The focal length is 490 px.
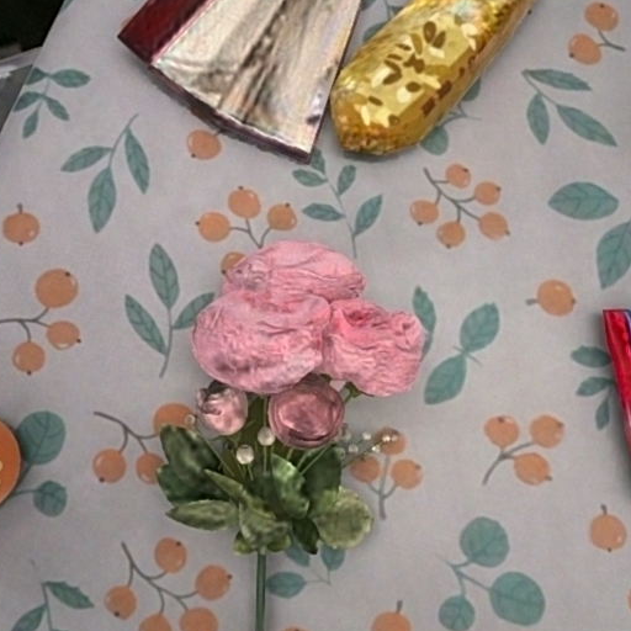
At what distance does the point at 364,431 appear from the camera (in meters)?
0.333

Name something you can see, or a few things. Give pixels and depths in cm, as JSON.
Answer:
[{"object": "golden snack packet", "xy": [414, 97], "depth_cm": 33.2}, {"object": "pink roses", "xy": [266, 330], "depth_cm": 21.7}]

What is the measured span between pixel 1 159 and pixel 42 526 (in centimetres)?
25.4

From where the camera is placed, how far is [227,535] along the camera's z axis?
0.320 m

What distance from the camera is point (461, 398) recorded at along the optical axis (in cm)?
34.0

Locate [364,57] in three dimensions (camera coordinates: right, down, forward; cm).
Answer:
(3.2, -17.6, 33.8)

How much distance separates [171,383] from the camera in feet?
1.072

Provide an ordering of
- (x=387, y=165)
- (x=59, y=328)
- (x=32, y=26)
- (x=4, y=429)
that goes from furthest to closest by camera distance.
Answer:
(x=32, y=26)
(x=387, y=165)
(x=59, y=328)
(x=4, y=429)

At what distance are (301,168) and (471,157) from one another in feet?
0.396

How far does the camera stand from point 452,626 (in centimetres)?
32.6

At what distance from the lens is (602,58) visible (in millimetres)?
372

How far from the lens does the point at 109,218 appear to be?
0.334 metres

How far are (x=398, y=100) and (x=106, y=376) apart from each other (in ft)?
0.886

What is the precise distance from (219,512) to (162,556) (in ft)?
0.231

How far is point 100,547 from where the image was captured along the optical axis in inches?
12.32

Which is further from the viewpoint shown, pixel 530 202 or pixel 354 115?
pixel 530 202

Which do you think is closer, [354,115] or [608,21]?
[354,115]

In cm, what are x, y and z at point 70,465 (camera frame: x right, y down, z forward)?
(-16.3, 10.0, 31.6)
